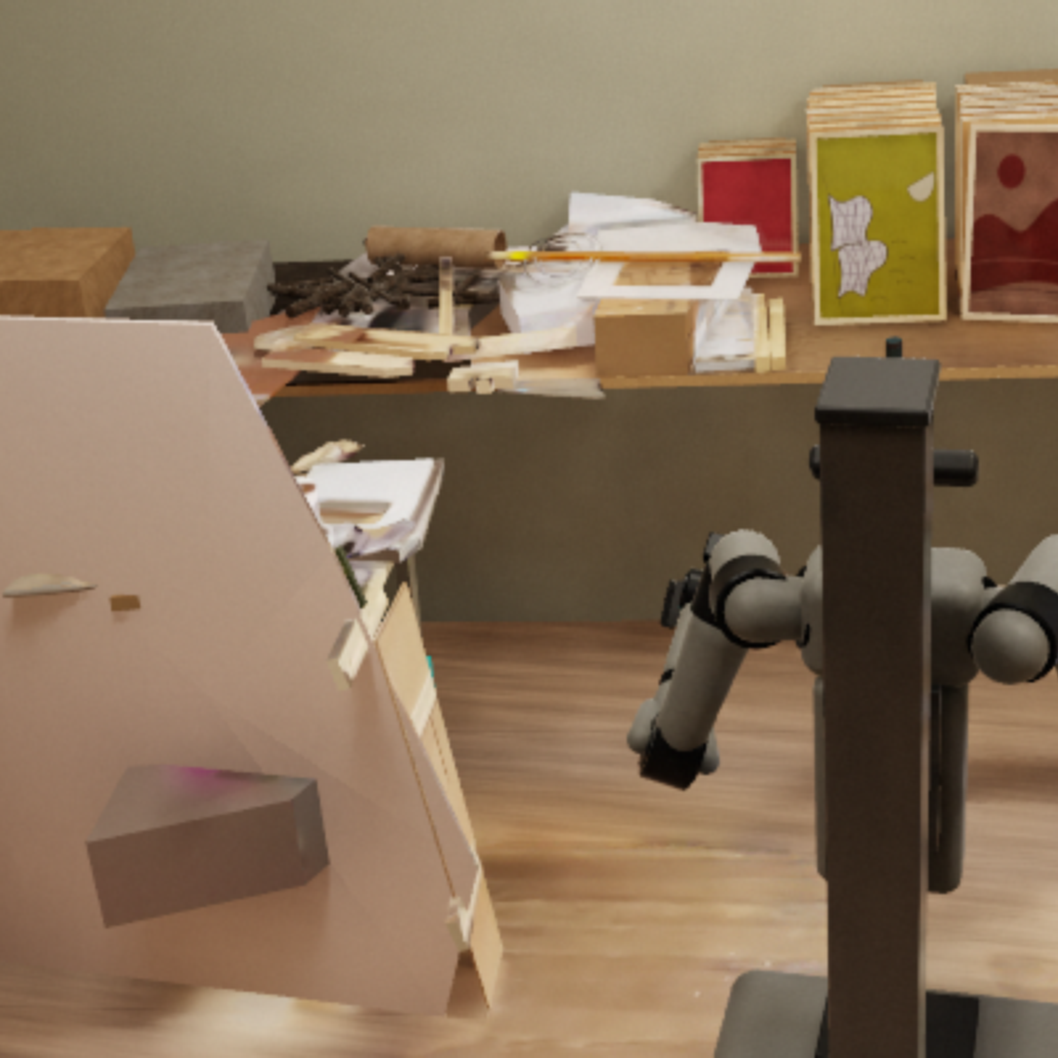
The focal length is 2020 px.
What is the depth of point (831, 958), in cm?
227.0
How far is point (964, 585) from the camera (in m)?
2.19
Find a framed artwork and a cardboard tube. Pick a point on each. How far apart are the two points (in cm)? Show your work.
Framed artwork: at (1054, 218), depth ~ 313.9 cm
Cardboard tube: at (429, 244), depth ~ 349.0 cm
Offset in the image plane ~ 98.4 cm
Depth offset = 349.0 - 313.9 = 35.1 cm
Straight-line distance = sqrt(offset in the image plane**2 + depth offset**2) = sqrt(98.4**2 + 35.1**2) = 104.5 cm
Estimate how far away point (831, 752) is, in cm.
213.8
